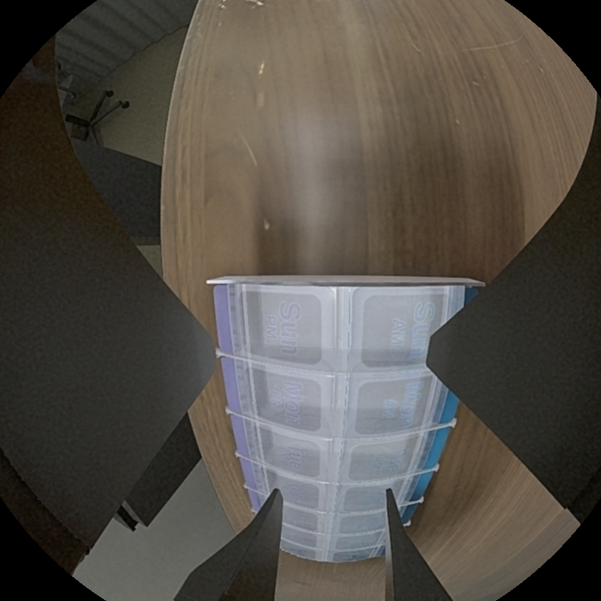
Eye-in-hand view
**Question:** The spot at pixel 228,92 is how far from the camera (inches)?
**Answer:** around 3.8 inches

**Question:** Is the spot at pixel 35,372 nearer to the point the photo was taken from than the spot at pixel 306,184? True or false?
**Answer:** true

**Question:** So how far away from us is the spot at pixel 310,156 in this picture (inches)?
**Answer:** around 3.8 inches

**Question:** What distance is there between the spot at pixel 500,228 and the spot at pixel 35,372 (inches)?
**Answer:** around 5.8 inches

**Question:** Determine whether the spot at pixel 500,228 is located at a distance greater than 7 inches from the camera. True or false?
**Answer:** false

**Question:** Where along the depth axis is the spot at pixel 222,114, counting from the camera (inches)?
**Answer:** around 3.9 inches

**Question:** Judge whether the spot at pixel 436,176 lies more than 1.9 inches away from the camera. True or false?
**Answer:** true

